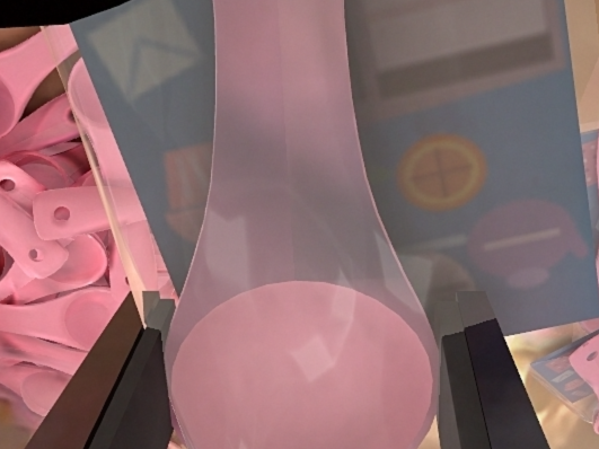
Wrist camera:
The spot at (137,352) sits 8.9 cm from the camera.
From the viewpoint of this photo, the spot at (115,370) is 8.6 cm away.
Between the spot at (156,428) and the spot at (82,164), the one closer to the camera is the spot at (156,428).
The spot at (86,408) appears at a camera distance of 8.1 cm.
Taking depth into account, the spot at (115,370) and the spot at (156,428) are 1.0 cm apart.
